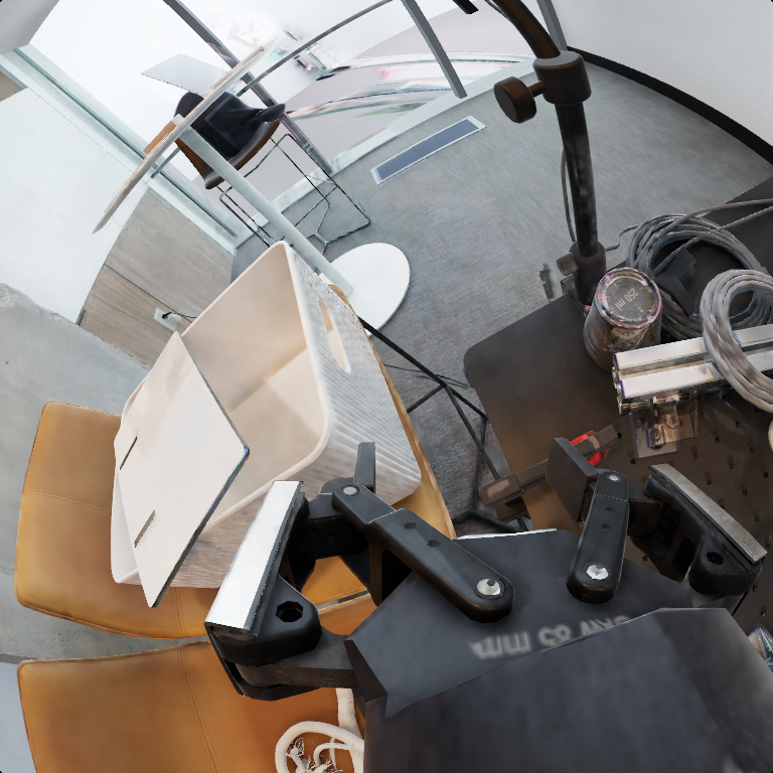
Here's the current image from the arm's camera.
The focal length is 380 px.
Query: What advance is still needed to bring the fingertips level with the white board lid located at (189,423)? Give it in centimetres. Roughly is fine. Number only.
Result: 15
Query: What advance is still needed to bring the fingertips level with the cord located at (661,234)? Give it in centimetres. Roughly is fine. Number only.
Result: 18
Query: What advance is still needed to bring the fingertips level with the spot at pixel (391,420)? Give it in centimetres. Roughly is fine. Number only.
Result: 19
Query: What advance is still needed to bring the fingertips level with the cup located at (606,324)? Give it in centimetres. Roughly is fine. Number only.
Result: 10
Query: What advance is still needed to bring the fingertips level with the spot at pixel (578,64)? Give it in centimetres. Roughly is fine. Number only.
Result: 3
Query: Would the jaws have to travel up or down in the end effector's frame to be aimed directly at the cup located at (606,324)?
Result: up
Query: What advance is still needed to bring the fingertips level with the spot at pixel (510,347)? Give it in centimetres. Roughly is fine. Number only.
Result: 21
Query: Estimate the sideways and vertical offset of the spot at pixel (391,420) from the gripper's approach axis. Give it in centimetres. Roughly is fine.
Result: 3 left, 6 down
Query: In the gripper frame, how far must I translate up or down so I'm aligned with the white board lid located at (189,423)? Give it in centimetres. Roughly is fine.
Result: 5 down
